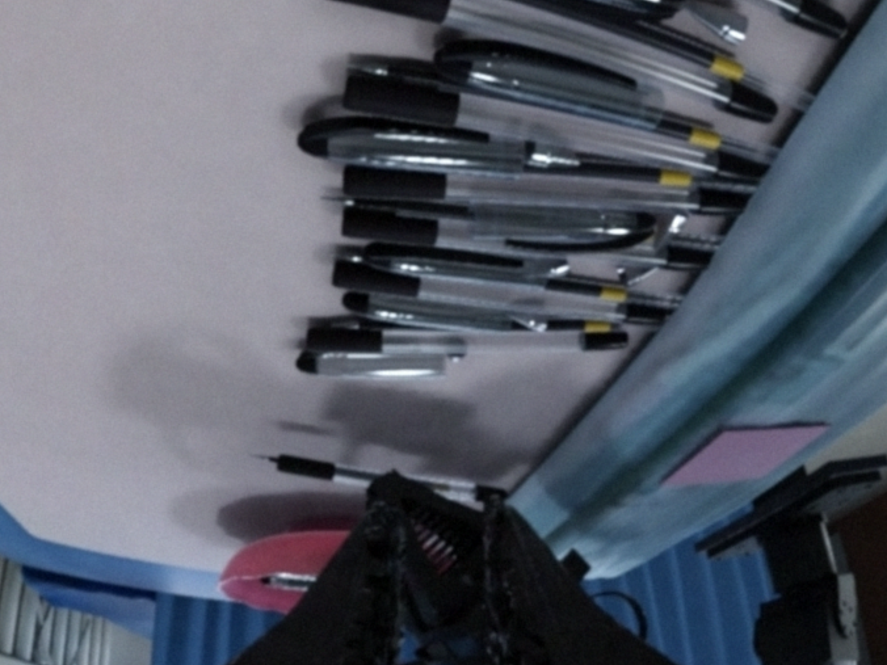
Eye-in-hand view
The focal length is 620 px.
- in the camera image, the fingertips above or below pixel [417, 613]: above
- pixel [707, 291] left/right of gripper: right
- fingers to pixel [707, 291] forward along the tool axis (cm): 11.9
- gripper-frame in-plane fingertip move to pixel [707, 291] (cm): 9.7 right, 1.3 down
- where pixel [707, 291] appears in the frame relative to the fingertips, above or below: above
